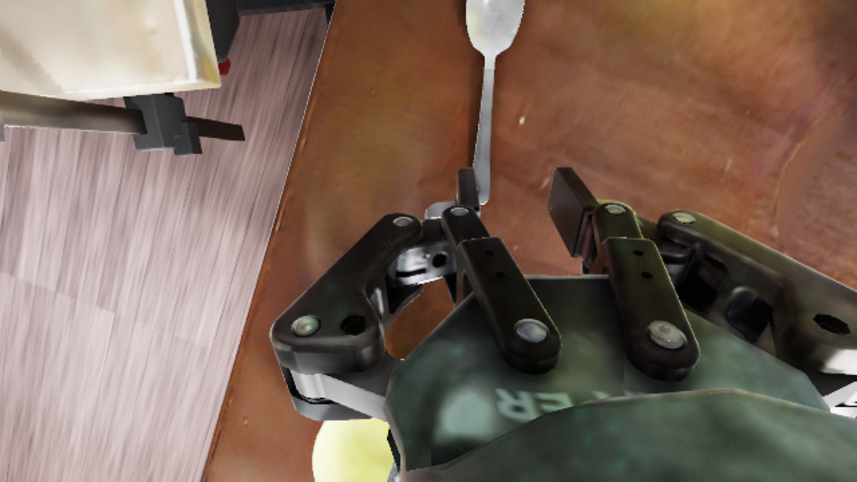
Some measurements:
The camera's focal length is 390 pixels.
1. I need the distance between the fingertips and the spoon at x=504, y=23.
10.4 centimetres.
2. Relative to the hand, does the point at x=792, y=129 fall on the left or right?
Right.
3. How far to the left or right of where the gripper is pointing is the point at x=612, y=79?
Right: 6.6 centimetres.
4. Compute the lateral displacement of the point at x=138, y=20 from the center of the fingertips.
Left: 19.1 centimetres.
